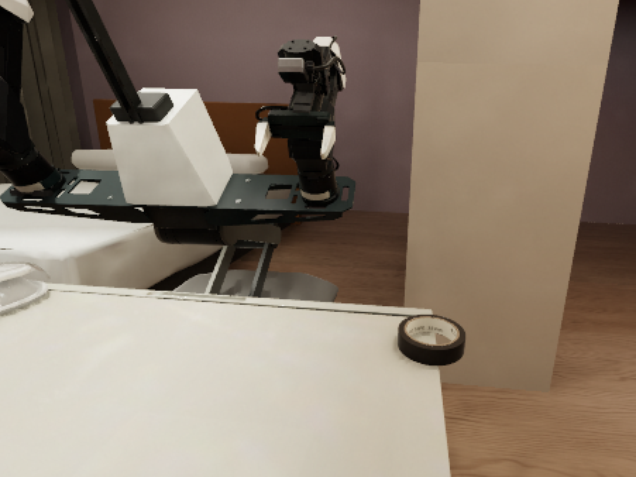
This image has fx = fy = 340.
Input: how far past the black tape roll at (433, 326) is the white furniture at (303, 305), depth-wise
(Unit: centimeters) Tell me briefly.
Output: It's 7.5 cm farther away.
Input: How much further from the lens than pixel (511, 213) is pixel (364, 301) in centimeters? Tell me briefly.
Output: Just about 83.6 cm.
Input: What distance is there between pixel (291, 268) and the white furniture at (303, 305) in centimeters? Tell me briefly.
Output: Roughly 186.5 cm.
